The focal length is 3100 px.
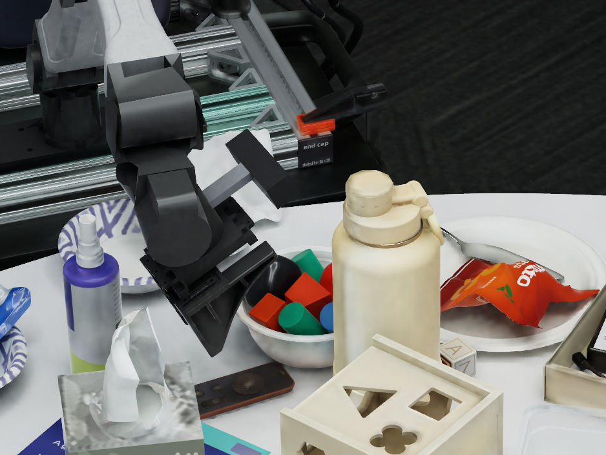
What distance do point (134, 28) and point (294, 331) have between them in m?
0.354

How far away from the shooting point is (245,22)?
3414 mm

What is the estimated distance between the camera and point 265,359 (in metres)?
2.965

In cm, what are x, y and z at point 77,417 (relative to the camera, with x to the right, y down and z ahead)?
(-19.1, 16.1, 262.7)

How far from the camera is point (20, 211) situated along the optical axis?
3152 millimetres

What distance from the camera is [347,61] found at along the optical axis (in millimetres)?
3345

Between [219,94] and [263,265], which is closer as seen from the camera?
[263,265]

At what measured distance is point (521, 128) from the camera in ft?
15.404

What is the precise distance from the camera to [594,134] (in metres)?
4.678

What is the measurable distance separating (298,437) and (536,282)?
393 millimetres

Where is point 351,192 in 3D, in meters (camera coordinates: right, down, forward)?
(0.043, -0.031, 2.745)

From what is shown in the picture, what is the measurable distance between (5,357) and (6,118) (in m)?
0.433

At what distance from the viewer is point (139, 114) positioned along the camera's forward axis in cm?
267.0

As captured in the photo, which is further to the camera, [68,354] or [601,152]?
[601,152]

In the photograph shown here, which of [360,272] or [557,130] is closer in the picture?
[360,272]

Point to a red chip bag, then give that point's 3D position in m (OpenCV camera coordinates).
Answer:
(521, 282), at (0.209, 0.053, 2.974)

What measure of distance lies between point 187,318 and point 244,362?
0.659 ft

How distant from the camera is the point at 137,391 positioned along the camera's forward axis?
2.659 metres
